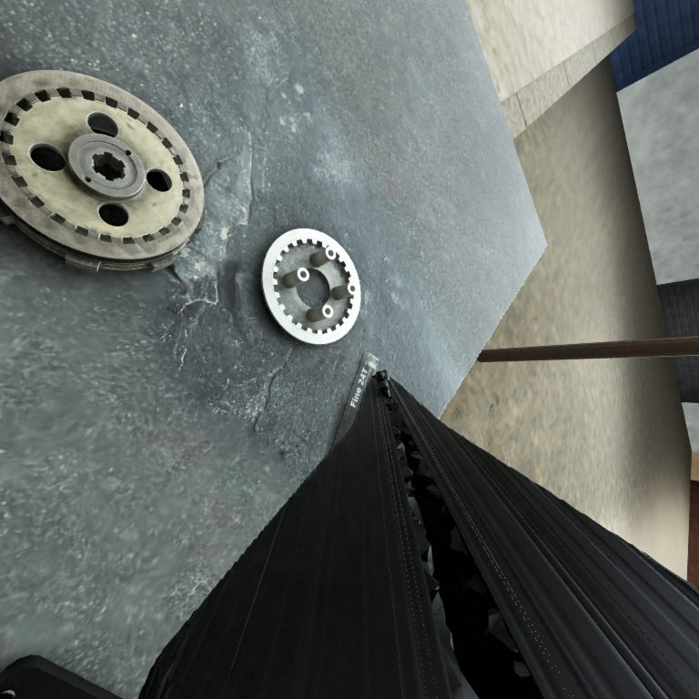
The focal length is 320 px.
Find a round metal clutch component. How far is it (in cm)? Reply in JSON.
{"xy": [61, 80], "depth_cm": 18.6}
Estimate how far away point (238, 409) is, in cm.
26.5
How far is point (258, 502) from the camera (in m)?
0.270
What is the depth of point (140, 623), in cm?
21.5
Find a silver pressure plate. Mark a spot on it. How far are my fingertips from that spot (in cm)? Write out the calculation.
Where the fingertips would meet: at (379, 393), depth: about 9.5 cm
Silver pressure plate: at (309, 321), depth: about 30.7 cm
Forward = object depth - fingertip depth = 30.7 - 9.5 = 21.2 cm
Right of the fingertips: about -4.6 cm
Down from the fingertips: about -3.9 cm
Distance = sqrt(forward^2 + right^2 + down^2) = sqrt(21.2^2 + (-4.6)^2 + (-3.9)^2) = 22.0 cm
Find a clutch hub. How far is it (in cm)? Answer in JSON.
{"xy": [64, 131], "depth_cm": 18.6}
